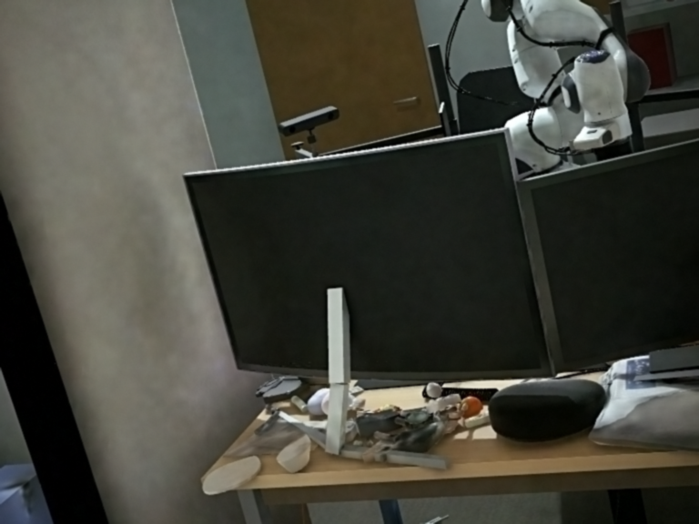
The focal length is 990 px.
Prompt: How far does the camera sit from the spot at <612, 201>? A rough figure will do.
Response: about 1.5 meters

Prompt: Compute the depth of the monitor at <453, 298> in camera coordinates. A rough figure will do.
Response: about 1.6 meters

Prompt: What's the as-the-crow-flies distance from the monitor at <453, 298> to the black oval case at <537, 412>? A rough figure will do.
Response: about 0.2 meters

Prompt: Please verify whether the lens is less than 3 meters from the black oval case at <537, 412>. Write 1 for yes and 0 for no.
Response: 1

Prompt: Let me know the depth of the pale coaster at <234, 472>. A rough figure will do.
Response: about 1.8 meters

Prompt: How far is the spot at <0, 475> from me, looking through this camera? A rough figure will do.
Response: about 2.5 meters

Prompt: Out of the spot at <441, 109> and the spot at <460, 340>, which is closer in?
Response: the spot at <460, 340>

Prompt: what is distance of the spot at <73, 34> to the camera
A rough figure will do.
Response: about 1.8 meters

